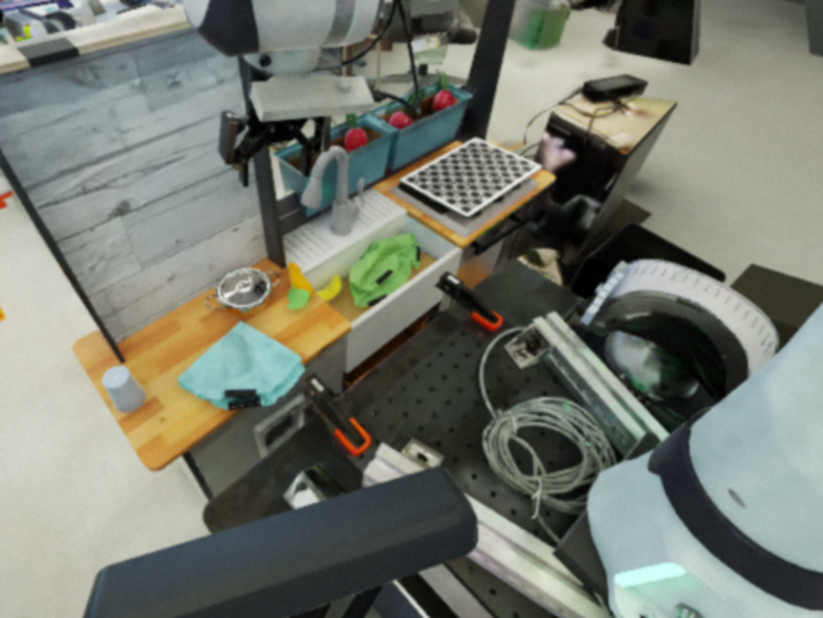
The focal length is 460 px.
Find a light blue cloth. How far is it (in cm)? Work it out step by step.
Position in the image: (242, 362)
Edges: (211, 404), (278, 342)
Size in pixels = √((278 - 211)² + (404 - 342)²) = 91 px
Physical size ≈ 14.6 cm
Distance = focal length · physical size / size in pixels = 460 · 14.6 / 91 = 73.8 cm
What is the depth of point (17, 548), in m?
1.08
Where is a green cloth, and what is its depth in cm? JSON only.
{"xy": [379, 276], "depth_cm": 100.9}
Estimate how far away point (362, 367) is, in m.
1.18
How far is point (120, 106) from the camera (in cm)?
58.7
